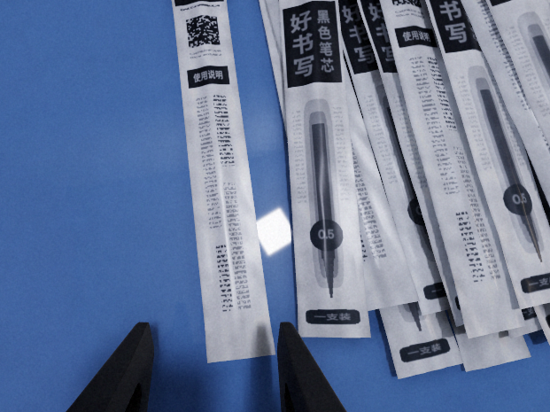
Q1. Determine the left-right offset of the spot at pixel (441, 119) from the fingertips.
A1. 86 millimeters to the right

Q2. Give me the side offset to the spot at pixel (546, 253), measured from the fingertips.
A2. 118 millimeters to the right

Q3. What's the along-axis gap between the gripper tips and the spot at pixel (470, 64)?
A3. 81 millimeters

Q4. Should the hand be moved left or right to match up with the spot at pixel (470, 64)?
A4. right

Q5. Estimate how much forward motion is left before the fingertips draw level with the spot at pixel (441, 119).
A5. 65 millimeters

